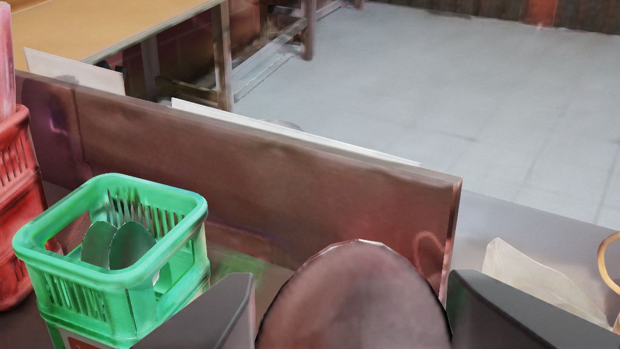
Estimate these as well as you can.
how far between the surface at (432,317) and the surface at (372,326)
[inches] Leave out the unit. 0.4
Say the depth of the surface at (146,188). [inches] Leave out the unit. 18.7
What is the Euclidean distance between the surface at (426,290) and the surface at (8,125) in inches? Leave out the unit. 21.2
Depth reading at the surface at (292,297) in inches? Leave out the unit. 4.1
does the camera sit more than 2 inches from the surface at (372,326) yes
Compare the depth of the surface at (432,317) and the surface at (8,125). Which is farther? surface at (8,125)
